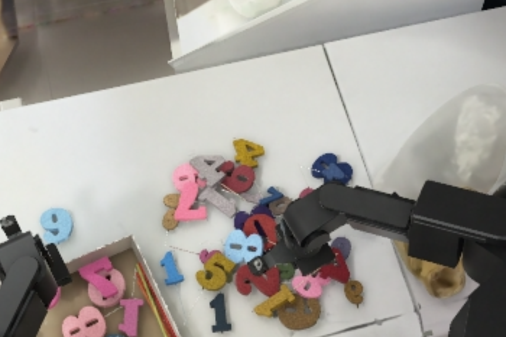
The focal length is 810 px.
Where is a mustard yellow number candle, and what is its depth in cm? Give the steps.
Position in the image: (271, 305)
Edge pixels: (256, 313), (293, 290)
Size in the image = √((293 - 256)² + (313 - 290)²) = 44 px
Actual size ≈ 8.0 cm
Depth = focal length × actual size / size in the image = 810 × 8.0 / 44 = 147.3 cm
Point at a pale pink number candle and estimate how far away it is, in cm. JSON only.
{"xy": [93, 295], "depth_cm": 145.9}
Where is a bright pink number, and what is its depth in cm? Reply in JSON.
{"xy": [91, 269], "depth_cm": 146.8}
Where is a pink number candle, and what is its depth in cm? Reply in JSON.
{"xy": [312, 291], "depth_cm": 148.6}
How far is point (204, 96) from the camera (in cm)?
166.9
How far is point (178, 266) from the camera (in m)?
1.506
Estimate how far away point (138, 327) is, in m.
1.451
